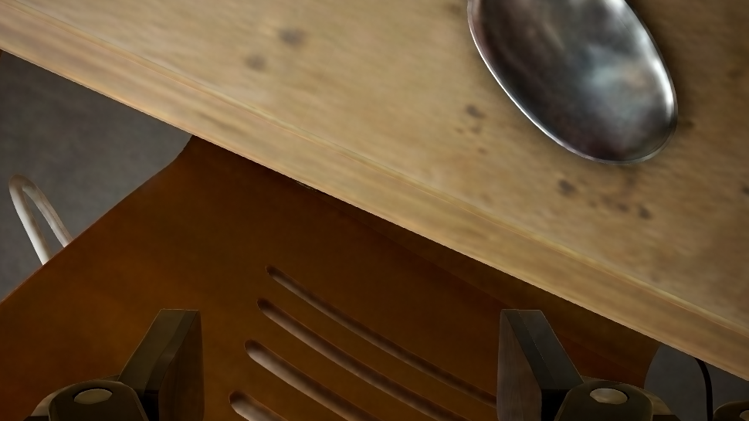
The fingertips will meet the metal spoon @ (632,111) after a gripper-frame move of 0.07 m right, 0.04 m up and 0.08 m forward.
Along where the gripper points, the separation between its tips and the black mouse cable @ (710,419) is 0.27 m.
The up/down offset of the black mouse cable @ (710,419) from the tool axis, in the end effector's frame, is 0.15 m down.
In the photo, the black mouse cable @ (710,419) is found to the right of the gripper.
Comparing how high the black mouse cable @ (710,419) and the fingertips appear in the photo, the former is lower.
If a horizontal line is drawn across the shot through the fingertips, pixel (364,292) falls above it.
